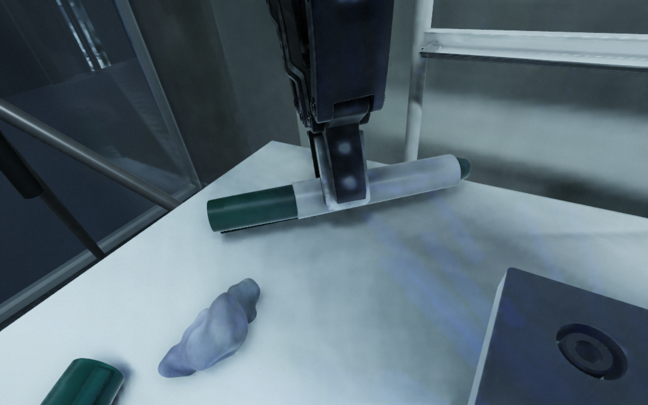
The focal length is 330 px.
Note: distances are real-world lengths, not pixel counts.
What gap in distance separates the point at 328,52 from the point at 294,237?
0.096 meters

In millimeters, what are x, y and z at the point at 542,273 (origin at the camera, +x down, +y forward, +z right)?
(30, 137, 92)

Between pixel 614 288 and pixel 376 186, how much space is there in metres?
0.104

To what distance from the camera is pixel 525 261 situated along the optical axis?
14.3 centimetres

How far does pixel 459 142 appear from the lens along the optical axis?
3.297 feet

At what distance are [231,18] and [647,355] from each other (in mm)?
1090

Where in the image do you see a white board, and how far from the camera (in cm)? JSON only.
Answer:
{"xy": [612, 47], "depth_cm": 47.6}

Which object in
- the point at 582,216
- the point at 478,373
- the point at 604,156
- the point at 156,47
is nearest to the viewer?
the point at 478,373

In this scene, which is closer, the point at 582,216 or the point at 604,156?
the point at 582,216

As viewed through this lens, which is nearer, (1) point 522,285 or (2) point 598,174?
(1) point 522,285

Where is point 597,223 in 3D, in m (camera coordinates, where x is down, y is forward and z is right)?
(0.010, 0.157, 0.132)

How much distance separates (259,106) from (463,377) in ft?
3.723

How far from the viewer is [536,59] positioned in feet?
1.554

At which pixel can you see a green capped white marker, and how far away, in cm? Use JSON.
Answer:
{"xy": [426, 169], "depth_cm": 17.0}

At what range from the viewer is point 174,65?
1.093 meters

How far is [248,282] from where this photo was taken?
0.440 ft

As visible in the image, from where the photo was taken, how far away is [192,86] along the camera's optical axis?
110.4 centimetres

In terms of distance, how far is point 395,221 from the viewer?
173 mm

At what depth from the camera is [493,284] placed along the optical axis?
5.34 inches
